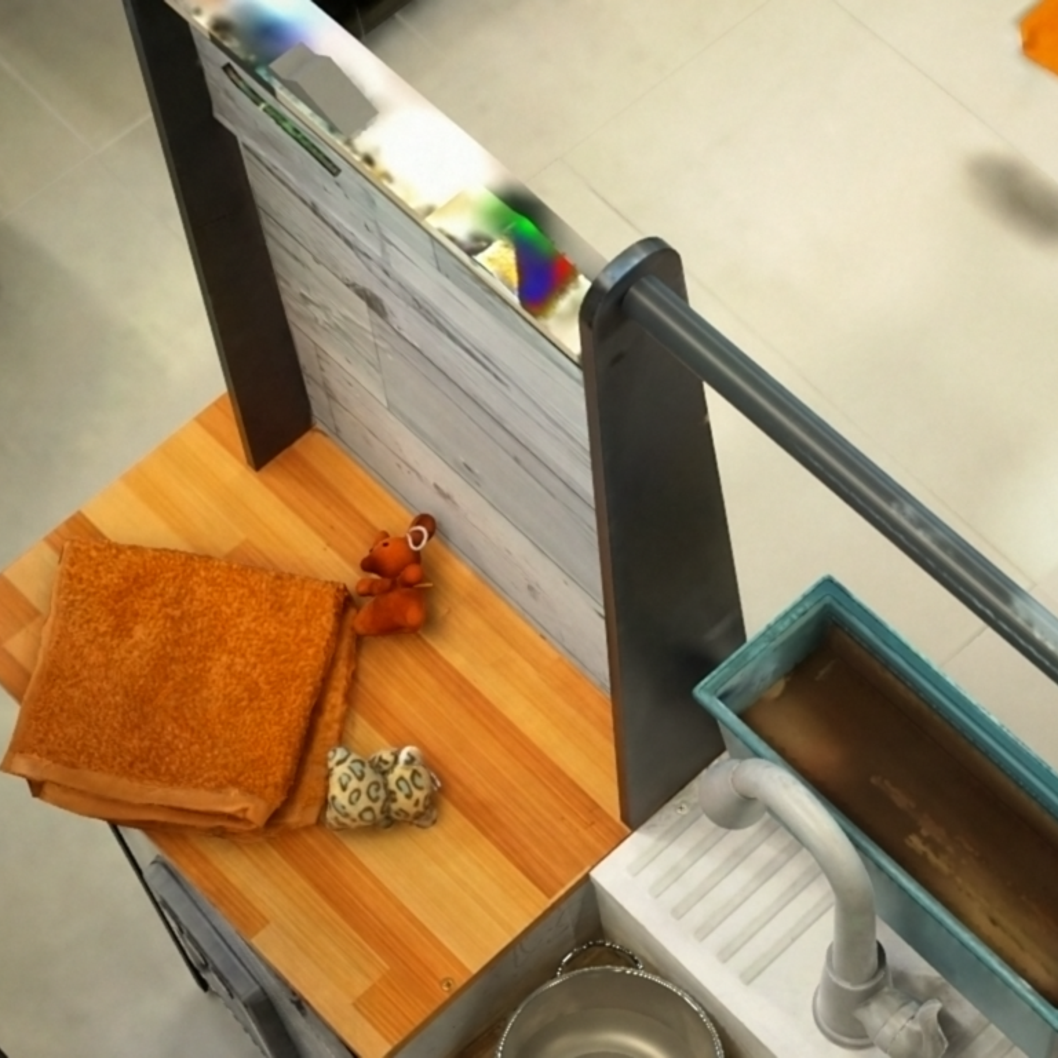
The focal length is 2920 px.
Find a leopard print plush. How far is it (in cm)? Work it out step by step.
Position in the image: (379, 805)
Opposite edges: (382, 827), (384, 748)
Apparent span = √((384 − 382)² + (827 − 748)²) = 79 px
Actual span ≈ 4.6 cm
Distance from the camera = focal length × actual span / apparent span = 2920 × 4.6 / 79 = 170.0 cm
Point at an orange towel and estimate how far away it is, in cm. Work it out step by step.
Position in the image: (159, 718)
Opposite edges: (35, 664), (344, 726)
Apparent span = √((344 − 35)² + (726 − 664)²) = 315 px
Actual span ≈ 19.1 cm
Distance from the camera = focal length × actual span / apparent span = 2920 × 19.1 / 315 = 177.1 cm
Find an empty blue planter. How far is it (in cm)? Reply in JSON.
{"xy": [886, 745], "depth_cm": 155.2}
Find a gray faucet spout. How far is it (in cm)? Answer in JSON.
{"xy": [743, 792], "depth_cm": 148.1}
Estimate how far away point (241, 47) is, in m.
1.367
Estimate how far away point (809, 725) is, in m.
1.560
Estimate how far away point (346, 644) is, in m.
1.728
